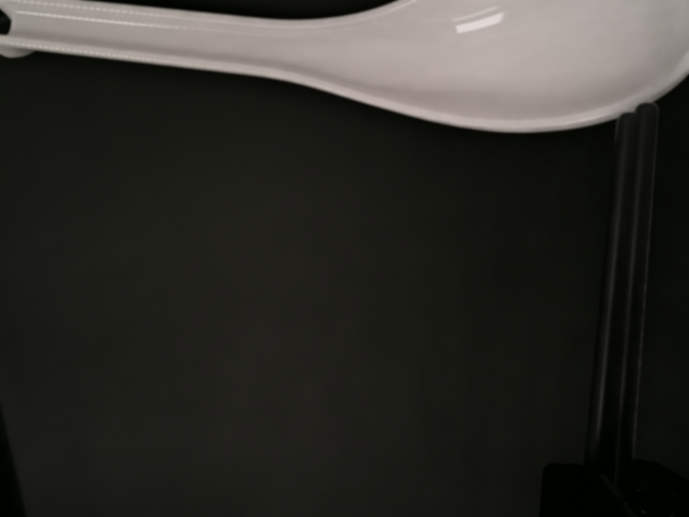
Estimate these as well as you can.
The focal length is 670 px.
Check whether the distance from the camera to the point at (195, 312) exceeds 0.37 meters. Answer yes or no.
No
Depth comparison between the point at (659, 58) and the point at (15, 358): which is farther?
point at (15, 358)
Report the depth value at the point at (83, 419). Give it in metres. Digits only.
0.193
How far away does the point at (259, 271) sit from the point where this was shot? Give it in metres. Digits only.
0.177
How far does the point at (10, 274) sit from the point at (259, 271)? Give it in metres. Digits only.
0.071
